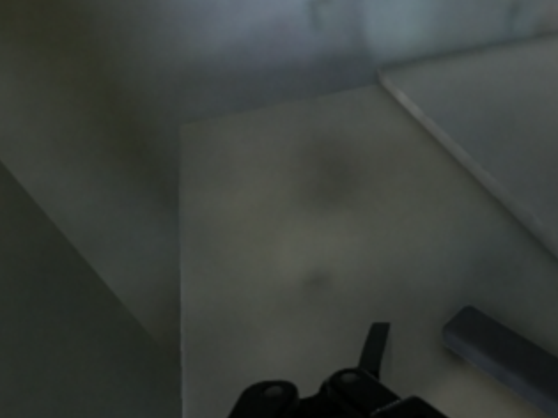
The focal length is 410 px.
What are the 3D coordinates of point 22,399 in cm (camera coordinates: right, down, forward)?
(-16.9, 14.2, 35.6)

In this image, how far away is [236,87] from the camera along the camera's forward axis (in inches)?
17.65

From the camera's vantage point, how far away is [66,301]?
464 millimetres

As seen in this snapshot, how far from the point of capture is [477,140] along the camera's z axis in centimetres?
29.4

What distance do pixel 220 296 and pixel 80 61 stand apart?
0.872 feet

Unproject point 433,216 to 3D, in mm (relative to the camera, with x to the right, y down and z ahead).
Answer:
(105, 5, 259)

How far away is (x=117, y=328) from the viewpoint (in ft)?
1.753

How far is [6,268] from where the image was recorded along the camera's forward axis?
40.8 cm

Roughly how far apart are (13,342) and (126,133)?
0.198m

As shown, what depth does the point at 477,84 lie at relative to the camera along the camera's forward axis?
0.372 m

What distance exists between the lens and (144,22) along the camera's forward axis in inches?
16.38

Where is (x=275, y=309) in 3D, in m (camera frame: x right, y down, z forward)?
(0.003, 0.056, 0.233)

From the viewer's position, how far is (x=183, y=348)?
0.231 metres

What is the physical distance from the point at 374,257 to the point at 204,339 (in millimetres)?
102

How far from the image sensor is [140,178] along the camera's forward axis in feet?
1.604
